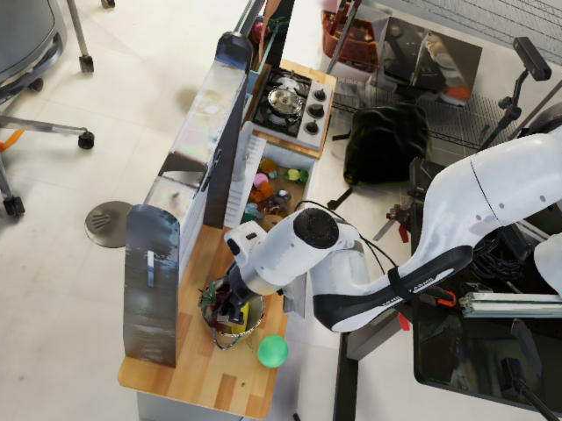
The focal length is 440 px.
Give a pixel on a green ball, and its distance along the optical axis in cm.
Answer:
(269, 350), 87.7 cm

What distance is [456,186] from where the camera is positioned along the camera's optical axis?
590 millimetres

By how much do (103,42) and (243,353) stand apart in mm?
1846

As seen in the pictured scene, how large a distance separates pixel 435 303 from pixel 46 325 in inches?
45.70

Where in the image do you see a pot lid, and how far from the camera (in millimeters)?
(282, 97), 1292 millimeters

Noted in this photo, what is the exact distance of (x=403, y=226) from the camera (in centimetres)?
117.4

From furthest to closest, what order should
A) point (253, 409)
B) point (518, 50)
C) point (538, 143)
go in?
point (518, 50) > point (253, 409) > point (538, 143)

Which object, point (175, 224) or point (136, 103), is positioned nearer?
point (175, 224)

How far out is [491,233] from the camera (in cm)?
108.5

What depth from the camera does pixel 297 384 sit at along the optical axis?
1478 millimetres

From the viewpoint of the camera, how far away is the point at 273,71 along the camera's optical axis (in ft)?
4.627

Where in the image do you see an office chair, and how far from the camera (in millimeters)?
(17, 26), 1269 millimeters

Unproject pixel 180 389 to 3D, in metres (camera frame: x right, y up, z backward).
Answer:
(-0.190, -0.341, -0.851)

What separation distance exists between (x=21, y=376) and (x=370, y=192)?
148.7 centimetres

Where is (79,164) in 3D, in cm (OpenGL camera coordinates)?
(-78.0, 17.9, -175.8)

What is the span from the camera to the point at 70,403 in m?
1.301

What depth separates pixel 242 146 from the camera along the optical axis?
973 millimetres

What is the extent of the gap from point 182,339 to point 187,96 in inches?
57.61

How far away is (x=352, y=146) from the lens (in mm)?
2065

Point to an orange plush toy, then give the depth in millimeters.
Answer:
(267, 187), 1242 millimeters

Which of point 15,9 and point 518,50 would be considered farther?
point 15,9
